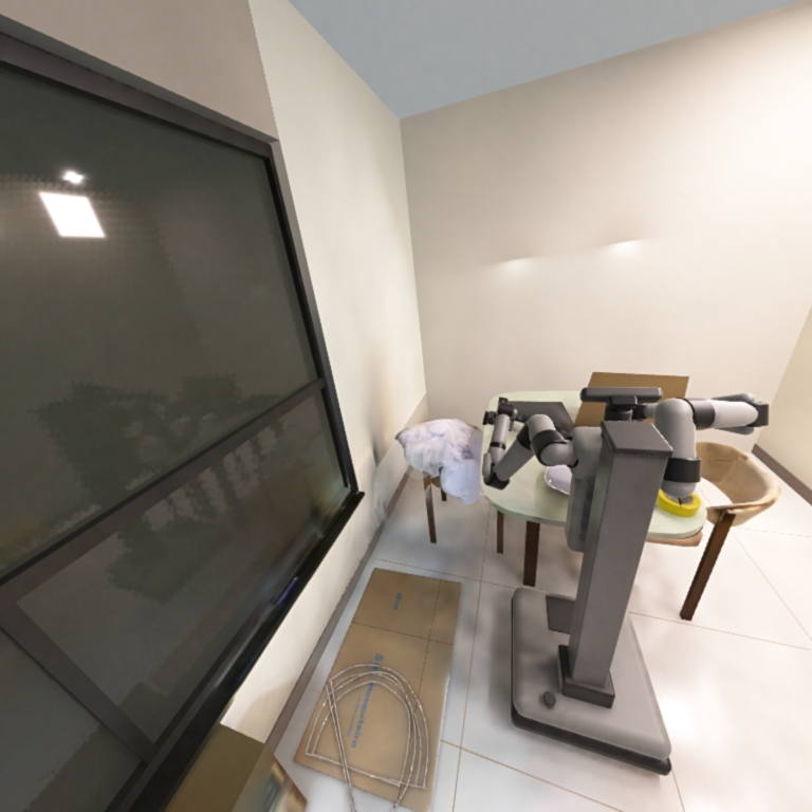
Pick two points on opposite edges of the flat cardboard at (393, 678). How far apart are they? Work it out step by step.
True size ≈ 52.1 cm
Endpoints: (336, 655), (446, 700)
Size in pixels = √((446 − 336)² + (700 − 655)²) = 119 px
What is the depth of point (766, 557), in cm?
165.5
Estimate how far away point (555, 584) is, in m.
1.66
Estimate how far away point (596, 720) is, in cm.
103.8
